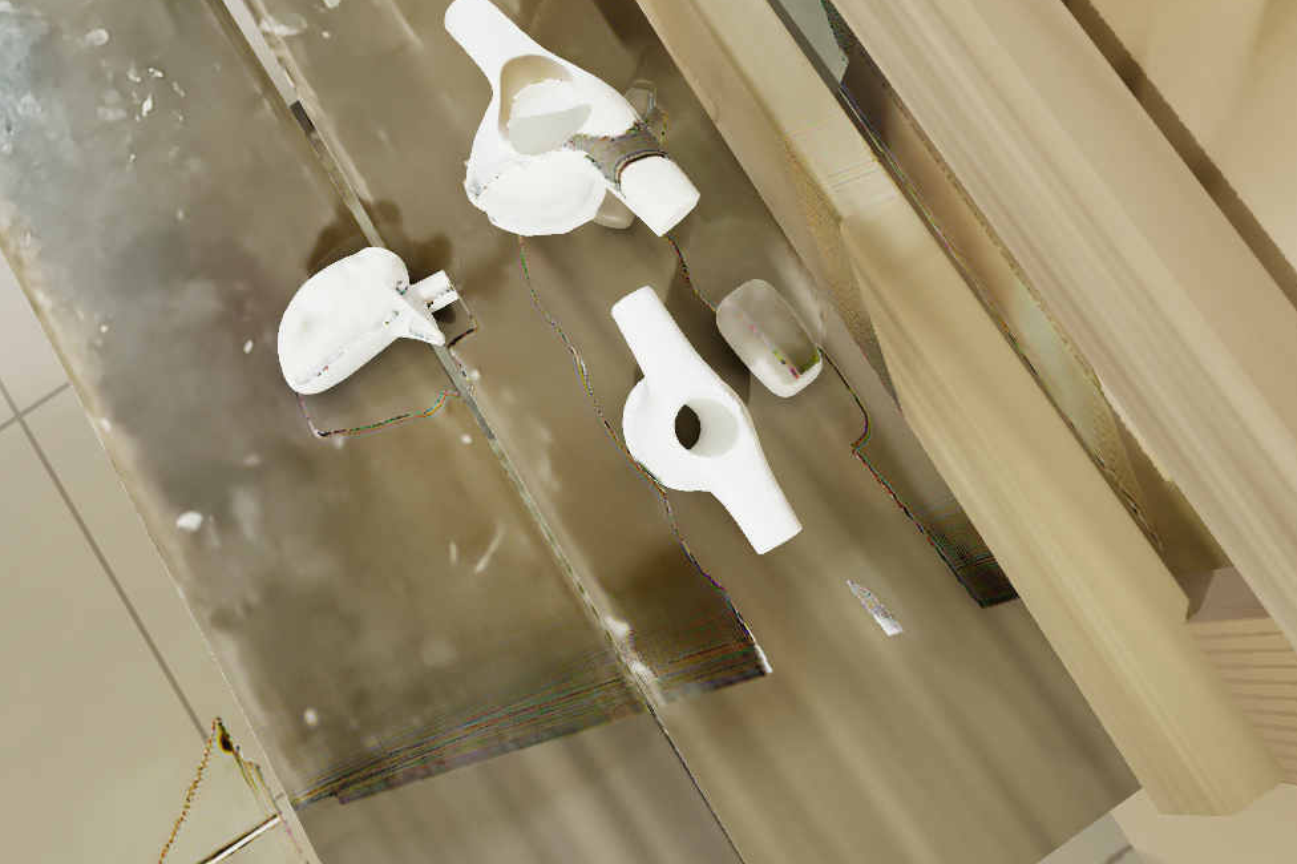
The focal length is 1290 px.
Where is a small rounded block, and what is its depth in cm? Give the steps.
Location: (779, 370)
Edges: (732, 292), (807, 385)
Span in pixels = √((807 - 732)² + (385 - 292)²) = 119 px
Real span ≈ 6.6 cm
Distance from the camera = focal length × real span / span in pixels = 1290 × 6.6 / 119 = 71.5 cm
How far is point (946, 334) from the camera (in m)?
0.609
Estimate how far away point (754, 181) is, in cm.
68.9
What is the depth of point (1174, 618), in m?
0.577
